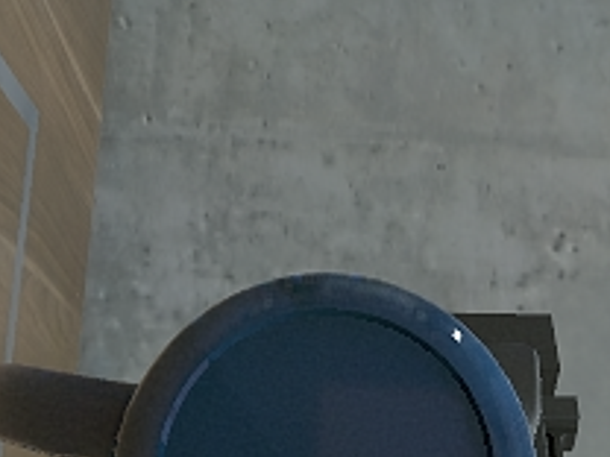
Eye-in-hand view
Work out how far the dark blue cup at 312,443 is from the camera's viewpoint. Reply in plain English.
The camera is separated from the dark blue cup at 312,443 by 20.3cm.
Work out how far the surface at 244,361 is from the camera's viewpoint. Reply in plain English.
The camera is separated from the surface at 244,361 by 20.6cm.
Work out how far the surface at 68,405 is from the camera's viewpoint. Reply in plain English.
The camera is separated from the surface at 68,405 by 22.7cm.
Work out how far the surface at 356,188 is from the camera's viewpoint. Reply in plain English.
The camera is separated from the surface at 356,188 by 105.5cm.
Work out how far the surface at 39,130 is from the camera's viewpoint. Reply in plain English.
The camera is separated from the surface at 39,130 by 83.7cm.
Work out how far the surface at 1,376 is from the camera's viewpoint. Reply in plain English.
The camera is separated from the surface at 1,376 by 24.8cm.
